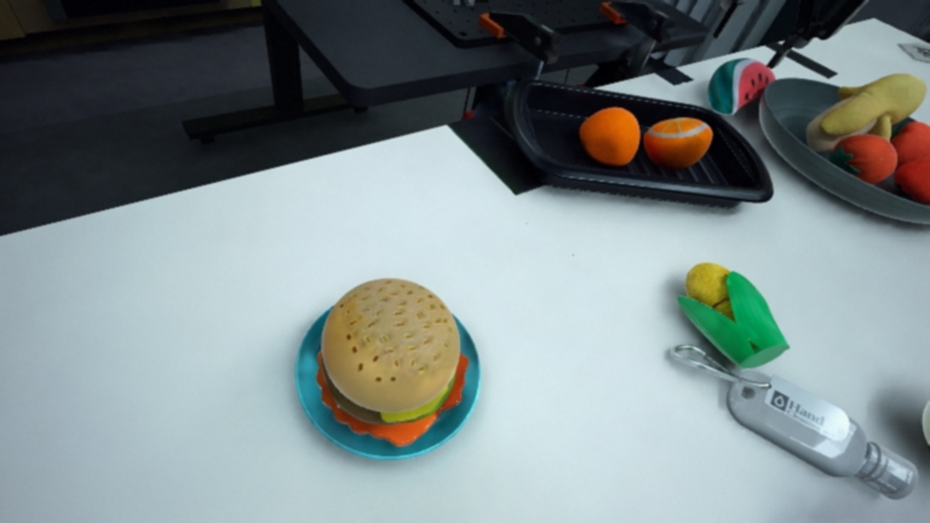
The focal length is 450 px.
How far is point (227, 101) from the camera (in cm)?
162.2
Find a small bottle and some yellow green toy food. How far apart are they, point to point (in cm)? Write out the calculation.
Small bottle: at (768, 411), depth ≈ 27.2 cm
Yellow green toy food: at (712, 296), depth ≈ 30.5 cm
Gap across the image ≈ 6.8 cm
Depth gap = 30.5 − 27.2 = 3.3 cm
Total distance = √(gap across the image² + depth gap²) = √(6.8² + 3.3²) = 7.6 cm
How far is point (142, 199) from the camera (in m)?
1.266
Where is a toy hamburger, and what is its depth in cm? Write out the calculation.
Location: (406, 366)
Edge pixels: (376, 438), (410, 280)
Size in the image = √((410 − 376)² + (438 − 280)²) = 162 px
Real size ≈ 7.6 cm
Distance from the camera = focal length × real size ÷ size in the image = 450 × 7.6 ÷ 162 = 21.1 cm
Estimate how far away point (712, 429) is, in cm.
27.3
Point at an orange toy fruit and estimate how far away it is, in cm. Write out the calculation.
Location: (690, 139)
Edge pixels: (678, 117), (678, 169)
Size in the image = 169 − 117 = 52 px
Real size ≈ 4.7 cm
Distance from the camera = focal length × real size ÷ size in the image = 450 × 4.7 ÷ 52 = 40.7 cm
